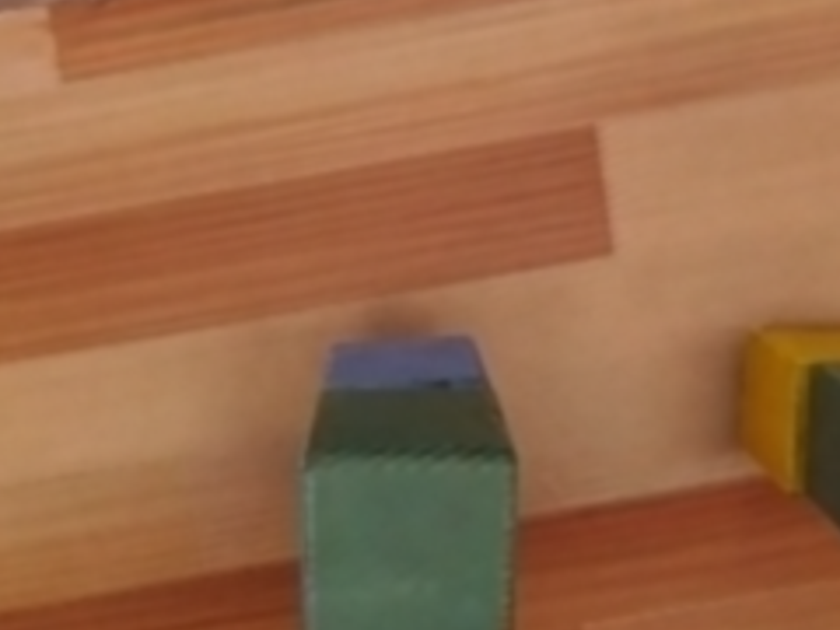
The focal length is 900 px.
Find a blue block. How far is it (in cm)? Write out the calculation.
Pixel: (428, 358)
Opposite edges: (325, 362), (482, 362)
Span in the image = 482 − 325 = 157 px
Real span ≈ 2.9 cm
Depth = focal length × real span ÷ span in the image = 900 × 2.9 ÷ 157 = 16.6 cm
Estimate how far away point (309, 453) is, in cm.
12.3
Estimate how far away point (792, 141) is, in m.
0.206
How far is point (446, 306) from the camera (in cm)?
21.0
